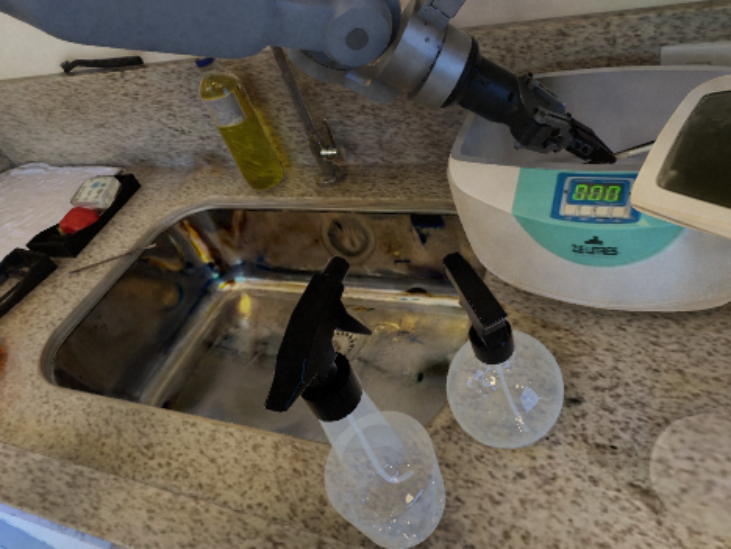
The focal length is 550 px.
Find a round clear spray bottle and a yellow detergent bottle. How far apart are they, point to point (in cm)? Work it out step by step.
Round clear spray bottle: at (497, 405), depth: about 41.6 cm
Yellow detergent bottle: at (261, 154), depth: about 82.5 cm
Gap across the image: about 38.7 cm
Depth gap = 82.5 - 41.6 = 40.9 cm
Distance = sqrt(gap across the image^2 + depth gap^2) = sqrt(38.7^2 + 40.9^2) = 56.3 cm
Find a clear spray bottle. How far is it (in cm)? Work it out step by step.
Location: (366, 452)
Edges: (332, 506), (430, 439)
Span in the image = sqrt((430 - 332)^2 + (506 - 439)^2) = 119 px
True span: about 8.3 cm
Distance from the camera = focal length * true span / span in the image = 550 * 8.3 / 119 = 38.4 cm
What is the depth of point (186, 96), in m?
0.866
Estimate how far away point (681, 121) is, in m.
0.350
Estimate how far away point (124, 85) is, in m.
0.893
